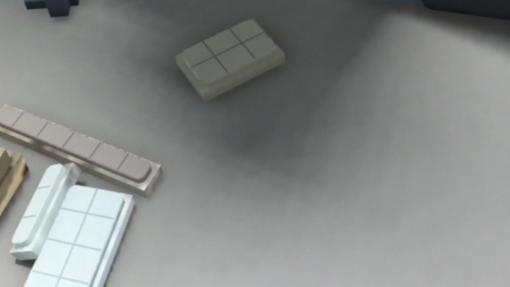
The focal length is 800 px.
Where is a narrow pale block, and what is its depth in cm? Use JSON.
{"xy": [61, 175], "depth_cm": 18.5}
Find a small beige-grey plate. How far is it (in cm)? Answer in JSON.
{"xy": [228, 57], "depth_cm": 20.4}
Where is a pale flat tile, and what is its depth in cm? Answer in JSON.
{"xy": [88, 212], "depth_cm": 17.9}
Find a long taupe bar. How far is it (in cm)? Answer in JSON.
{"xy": [66, 142], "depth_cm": 19.4}
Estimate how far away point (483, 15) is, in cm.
20.2
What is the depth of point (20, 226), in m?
0.18
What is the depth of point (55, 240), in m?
0.17
